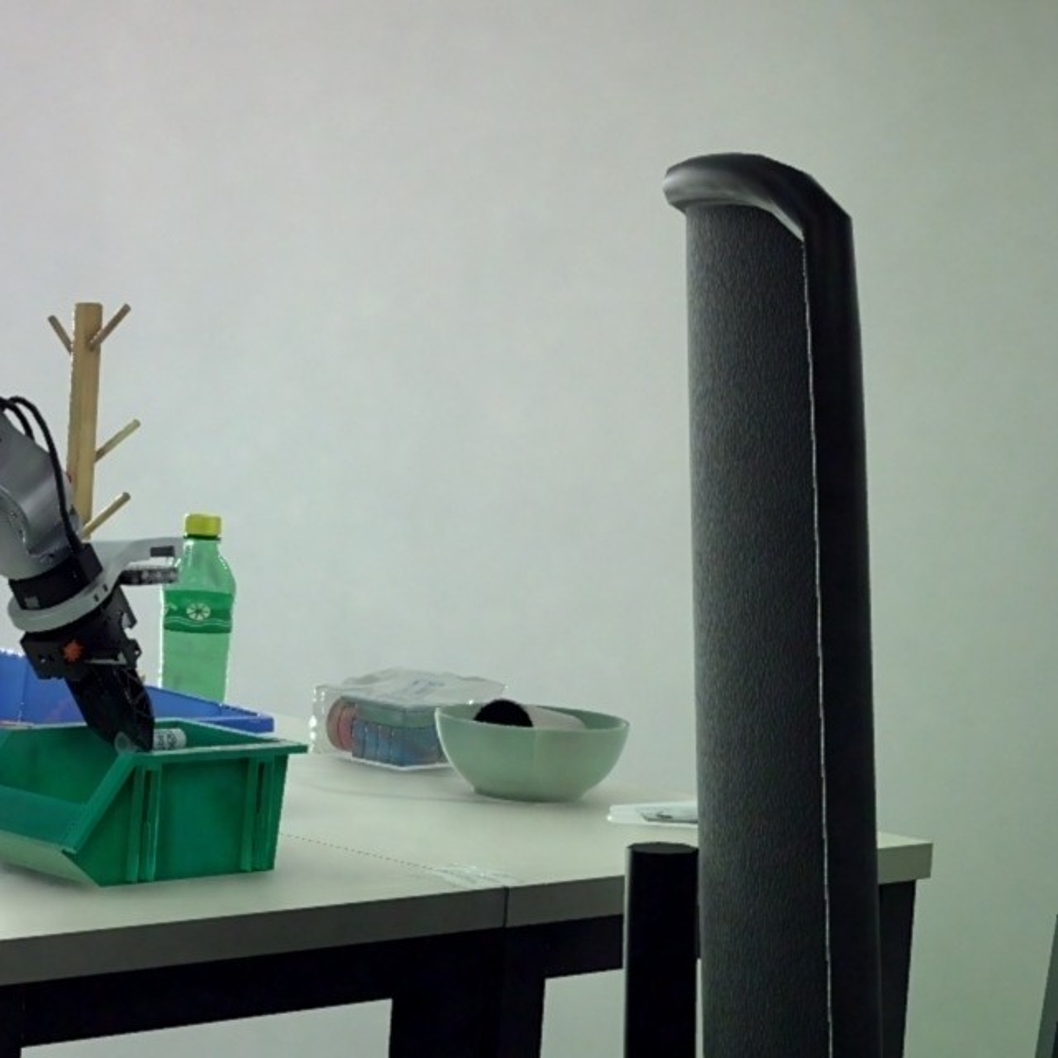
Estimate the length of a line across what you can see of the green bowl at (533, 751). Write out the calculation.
Real size ≈ 12.5 cm
Edges: (441, 746), (618, 760)
Apparent size = √((618 − 441)² + (760 − 746)²) = 178 px
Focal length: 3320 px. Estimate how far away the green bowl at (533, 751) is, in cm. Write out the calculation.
Distance = focal length × real size / apparent size = 3320 × 12.5 / 178 = 233.1 cm
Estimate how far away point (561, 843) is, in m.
2.173
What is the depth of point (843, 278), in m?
1.563
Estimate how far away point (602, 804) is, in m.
2.359
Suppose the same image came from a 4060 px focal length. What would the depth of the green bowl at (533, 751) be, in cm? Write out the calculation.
Distance = focal length × real size / apparent size = 4060 × 12.5 / 178 = 285.1 cm
